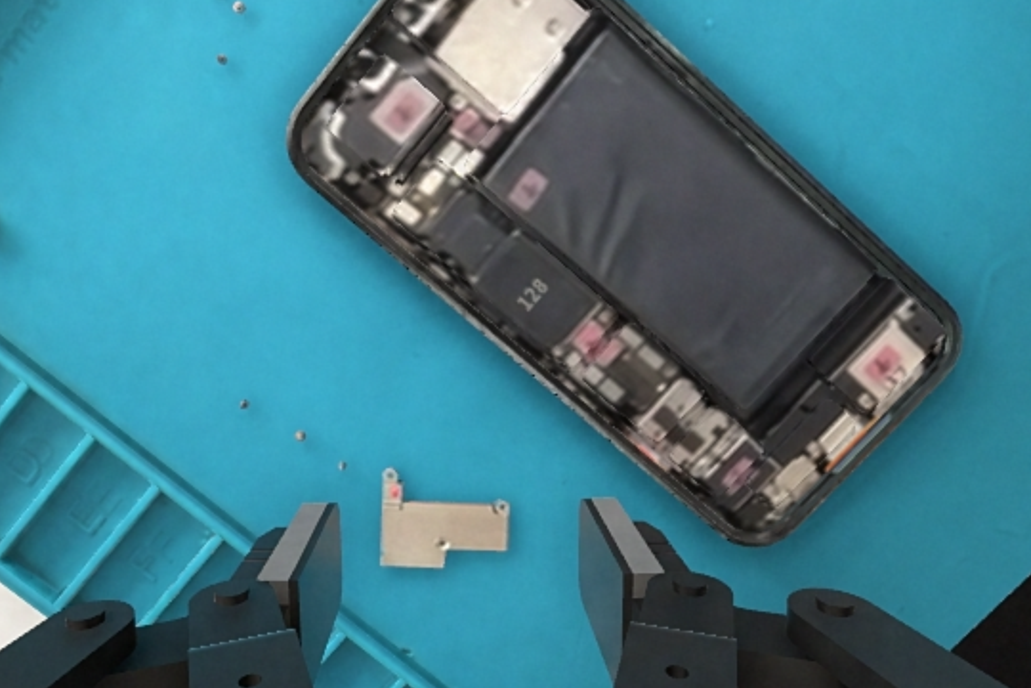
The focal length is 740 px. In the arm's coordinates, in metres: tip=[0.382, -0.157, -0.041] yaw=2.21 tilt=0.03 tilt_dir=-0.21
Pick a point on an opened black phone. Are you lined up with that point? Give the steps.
Opened black phone: at (552, 140)
Spot straight below the gripper: (462, 494)
Error right in the image ~ 0.021 m
Error up in the image ~ 0.082 m
Image right, in the arm's axes = (cos(yaw), sin(yaw)) = (cos(2.21), sin(2.21)) = (-0.597, 0.803)
Image up, in the arm's axes = (-sin(yaw), cos(yaw)) = (-0.803, -0.597)
Move = error right * image right + error up * image up = 0.021 * (-0.597, 0.803) + 0.082 * (-0.803, -0.597) = (-0.078, -0.032) m
Target = tip + move = (0.382, -0.157) + (-0.078, -0.032) = (0.304, -0.189) m
Length of the move = sqrt((-0.078)**2 + (-0.032)**2) = 0.084 m
Lined up (within 0.02 m)? 0.084 >= 0.02, so no
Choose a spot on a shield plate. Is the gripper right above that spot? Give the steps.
Shield plate: at (445, 530)
Spot straight below the gripper: (462, 494)
Error right in the image ~ -0.004 m
Error up in the image ~ -0.008 m
Image right, in the arm's axes = (cos(yaw), sin(yaw)) = (cos(2.21), sin(2.21)) = (-0.597, 0.803)
Image up, in the arm's axes = (-sin(yaw), cos(yaw)) = (-0.803, -0.597)
Move = error right * image right + error up * image up = -0.004 * (-0.597, 0.803) + (-0.008) * (-0.803, -0.597) = (0.009, 0.002) m
Target = tip + move = (0.382, -0.157) + (0.009, 0.002) = (0.391, -0.155) m
Length of the move = sqrt(0.009**2 + 0.002**2) = 0.009 m
Lined up (within 0.02 m)? 0.009 < 0.02, so yes
